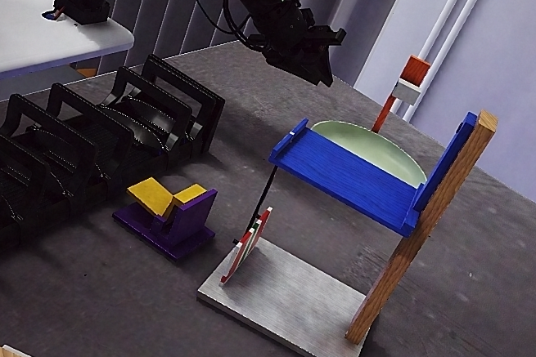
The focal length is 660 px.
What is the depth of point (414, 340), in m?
0.744
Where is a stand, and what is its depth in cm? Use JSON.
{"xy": [281, 285], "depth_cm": 70.0}
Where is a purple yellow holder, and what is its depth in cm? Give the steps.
Position in the image: (178, 220)
Edge pixels: (136, 183), (212, 238)
Span in pixels = √((212 - 136)² + (238 - 183)²) = 94 px
Physical span ≈ 9.8 cm
Distance from the camera = focal length × physical span / span in pixels = 660 × 9.8 / 94 = 68.8 cm
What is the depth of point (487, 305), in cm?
86.8
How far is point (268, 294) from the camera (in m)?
0.680
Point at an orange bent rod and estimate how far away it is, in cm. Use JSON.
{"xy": [412, 82], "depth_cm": 92.8}
